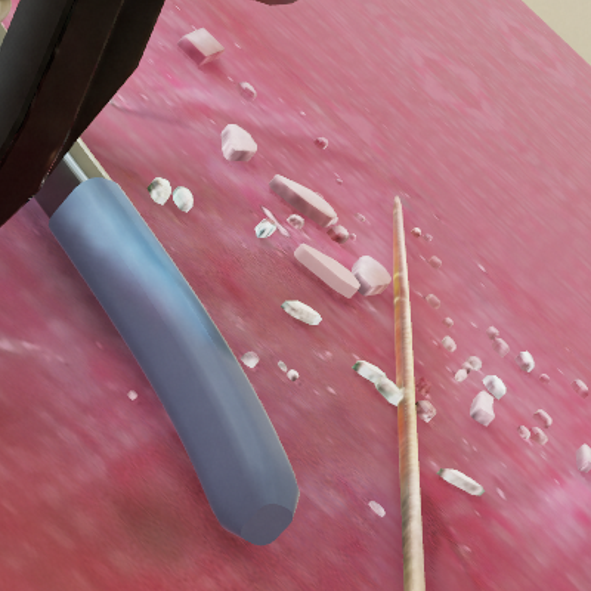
Question: depth of the wooden skewer at (408,491)
a) 124 millimeters
b) 244 millimeters
c) 481 millimeters
Answer: c

Question: What depth would a depth sensor at the camera report for the spot at pixel (22,42)?
a) 578 millimeters
b) 383 millimeters
Answer: b

Question: what is distance of the spot at pixel (62,65) to the camera
a) 778 millimeters
b) 369 millimeters
Answer: b

Question: Looking at this photo, would you say the pliers at (82,226) is nearer to the camera than the pale pink slab at (305,197)?
a) No
b) Yes
Answer: b

Question: Give me the range from the camera to the spot at pixel (61,52).
a) 999 millimeters
b) 368 millimeters
c) 224 millimeters
d) 607 millimeters
Answer: b

Question: Depth to the spot at pixel (217,472), please.
a) 683 millimeters
b) 414 millimeters
Answer: b

